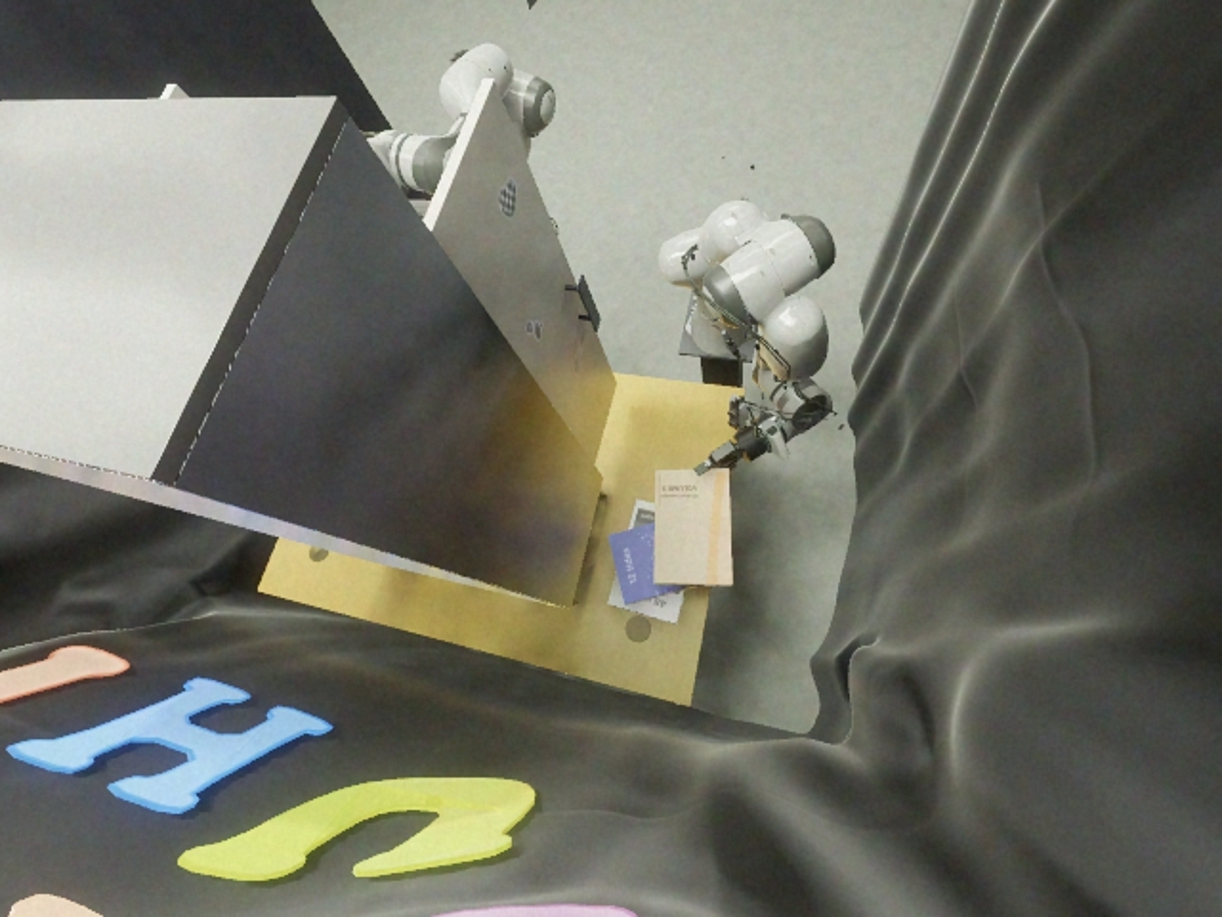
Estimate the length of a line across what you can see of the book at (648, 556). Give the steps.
Actual span ≈ 16.3 cm
Edges: (641, 527), (659, 596)
Apparent span = √((659 - 641)² + (596 - 527)²) = 71 px
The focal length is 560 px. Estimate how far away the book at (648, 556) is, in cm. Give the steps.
Distance = focal length · actual span / apparent span = 560 · 16.3 / 71 = 128.6 cm
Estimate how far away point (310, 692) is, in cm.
117.1
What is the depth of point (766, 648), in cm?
193.2
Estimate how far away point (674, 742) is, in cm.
109.5
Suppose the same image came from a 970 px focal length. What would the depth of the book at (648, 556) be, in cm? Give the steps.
Distance = focal length · actual span / apparent span = 970 · 16.3 / 71 = 222.7 cm
